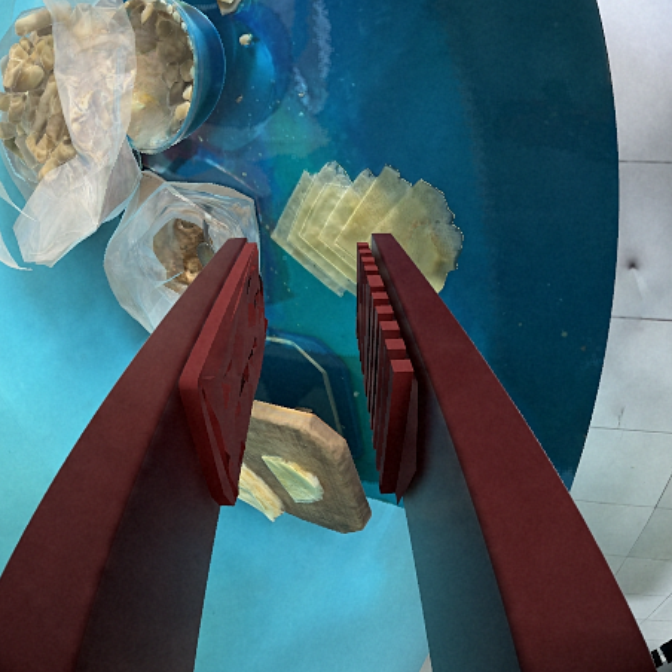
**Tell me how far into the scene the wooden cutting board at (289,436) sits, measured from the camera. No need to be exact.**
About 34 centimeters.

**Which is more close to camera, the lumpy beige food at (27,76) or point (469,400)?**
Point (469,400).

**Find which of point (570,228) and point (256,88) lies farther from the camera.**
Point (256,88).

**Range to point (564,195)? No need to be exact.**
About 18 centimeters.

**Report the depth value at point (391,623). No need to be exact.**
About 146 centimeters.

